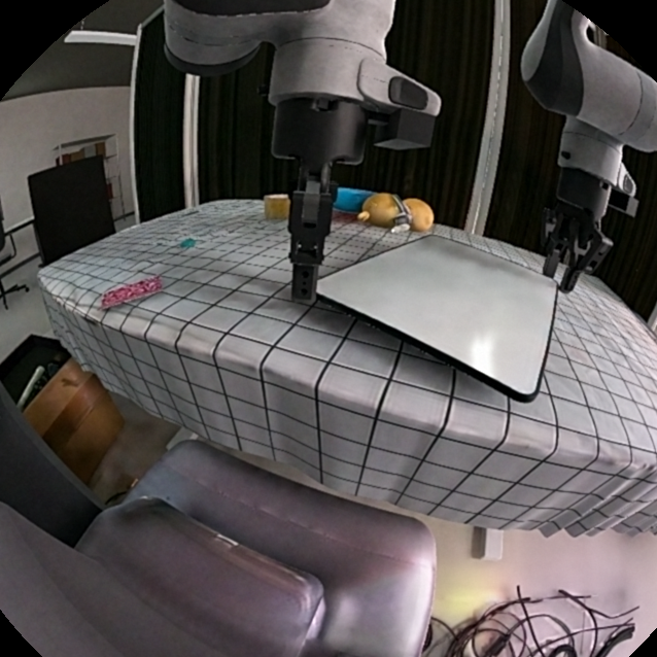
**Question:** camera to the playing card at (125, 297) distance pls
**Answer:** Around 30.2cm

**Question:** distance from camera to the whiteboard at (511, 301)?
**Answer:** Around 26.8cm

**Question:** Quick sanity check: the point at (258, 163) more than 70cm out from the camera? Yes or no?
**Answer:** Yes

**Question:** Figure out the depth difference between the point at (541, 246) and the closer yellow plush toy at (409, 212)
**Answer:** Around 27.6cm

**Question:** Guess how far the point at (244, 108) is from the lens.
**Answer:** Around 82.0cm

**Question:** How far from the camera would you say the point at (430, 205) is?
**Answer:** Around 82.5cm

